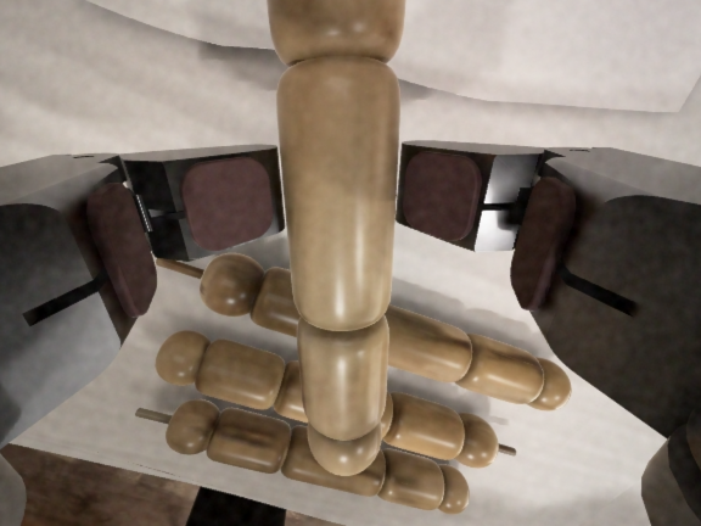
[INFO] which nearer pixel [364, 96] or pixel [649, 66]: pixel [364, 96]
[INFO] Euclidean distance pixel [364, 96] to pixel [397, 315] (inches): 6.7
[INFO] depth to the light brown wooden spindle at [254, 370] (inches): 9.6
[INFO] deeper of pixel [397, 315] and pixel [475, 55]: pixel [397, 315]
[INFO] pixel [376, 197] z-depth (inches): 4.4
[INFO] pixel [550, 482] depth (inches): 15.2
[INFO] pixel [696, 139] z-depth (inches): 8.7
